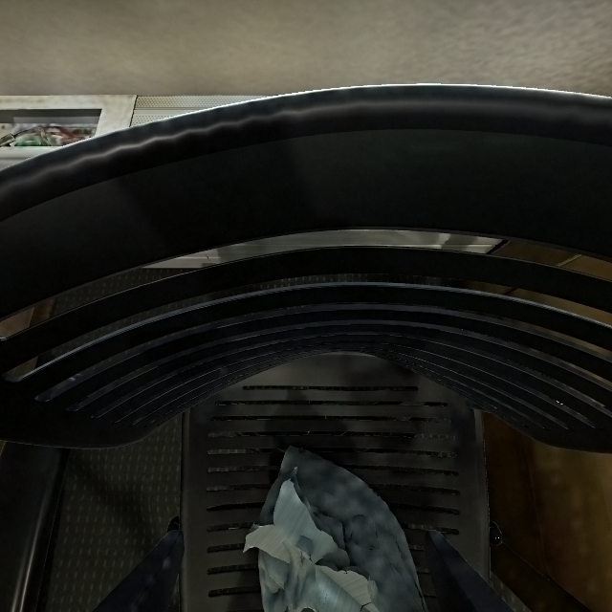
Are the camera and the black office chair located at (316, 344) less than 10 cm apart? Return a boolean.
false
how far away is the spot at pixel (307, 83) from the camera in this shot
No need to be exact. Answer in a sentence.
As far as I can tell, the spot at pixel (307, 83) is 46 cm from the camera.
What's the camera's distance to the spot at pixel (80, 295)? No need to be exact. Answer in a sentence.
Relative to the camera, the spot at pixel (80, 295) sits at a depth of 101 cm.
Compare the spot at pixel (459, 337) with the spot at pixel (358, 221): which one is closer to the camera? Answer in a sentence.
Comparing how far the spot at pixel (459, 337) and the spot at pixel (358, 221) are from the camera, the nearer is the spot at pixel (358, 221).
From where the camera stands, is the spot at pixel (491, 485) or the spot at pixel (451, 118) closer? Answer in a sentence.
Of the spot at pixel (491, 485) and the spot at pixel (451, 118), the camera is closer to the spot at pixel (451, 118).
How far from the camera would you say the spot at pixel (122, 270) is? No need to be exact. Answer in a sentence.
The spot at pixel (122, 270) sits 12 cm from the camera.
